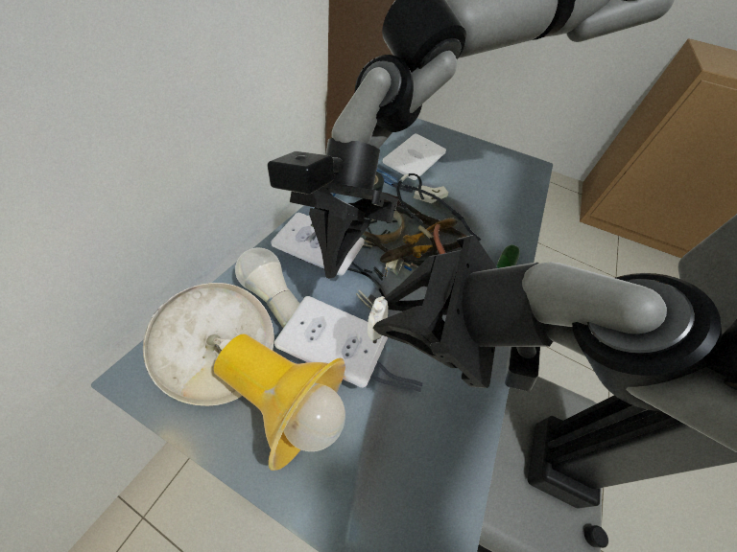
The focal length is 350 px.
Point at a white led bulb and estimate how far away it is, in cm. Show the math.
Position in the image: (256, 267)
Endpoints: (245, 251), (274, 293)
Size in pixels = sqrt((274 - 245)**2 + (293 - 251)**2) = 51 px
Physical size ~ 6.9 cm
Distance = focal length * physical size / size in pixels = 350 * 6.9 / 51 = 47.4 cm
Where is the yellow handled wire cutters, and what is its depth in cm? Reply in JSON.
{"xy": [406, 247], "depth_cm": 53.9}
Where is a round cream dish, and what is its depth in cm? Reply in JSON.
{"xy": [217, 339], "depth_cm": 37.4}
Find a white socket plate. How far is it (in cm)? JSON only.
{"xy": [404, 158], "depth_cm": 68.3}
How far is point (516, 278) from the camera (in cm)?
22.4
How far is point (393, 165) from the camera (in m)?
0.669
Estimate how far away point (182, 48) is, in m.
0.508
